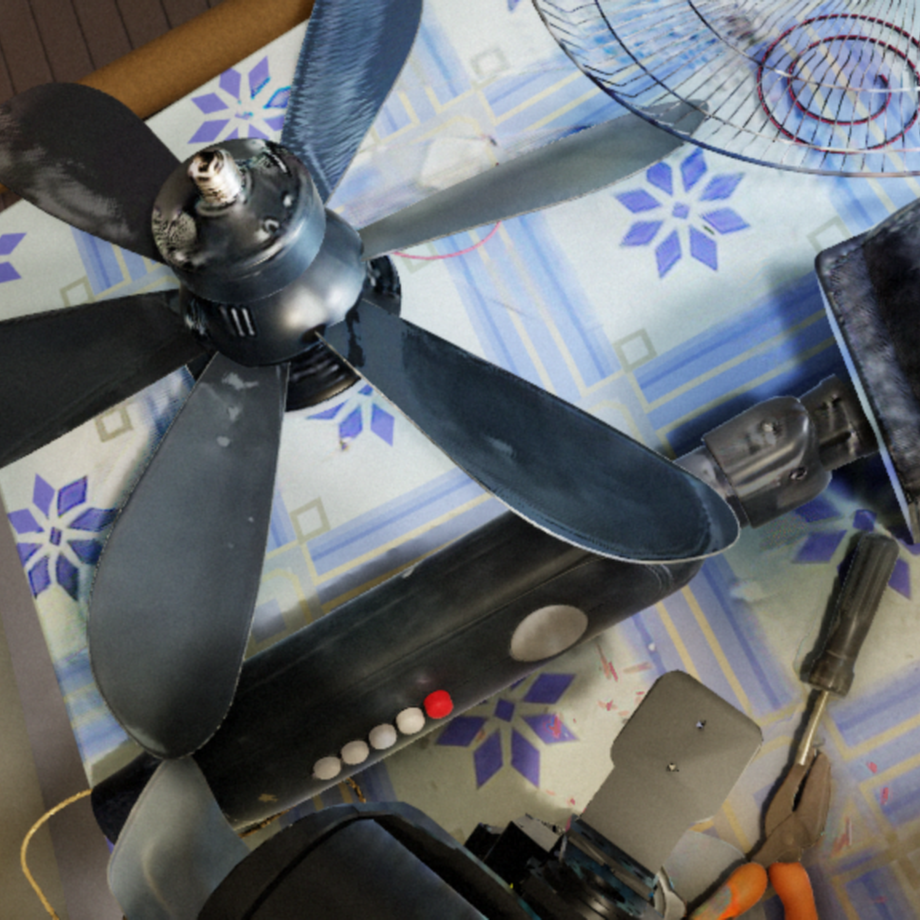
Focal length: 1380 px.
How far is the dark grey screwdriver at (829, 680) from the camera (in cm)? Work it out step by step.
True size ≈ 13.4 cm
Edge pixels: (800, 763), (882, 535)
Size in pixels = √((882 - 800)² + (763 - 535)²) = 242 px
Depth = focal length × true size / size in pixels = 1380 × 13.4 / 242 = 76.4 cm
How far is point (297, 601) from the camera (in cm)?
88.4
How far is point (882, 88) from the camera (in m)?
0.869
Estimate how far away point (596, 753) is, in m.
0.799
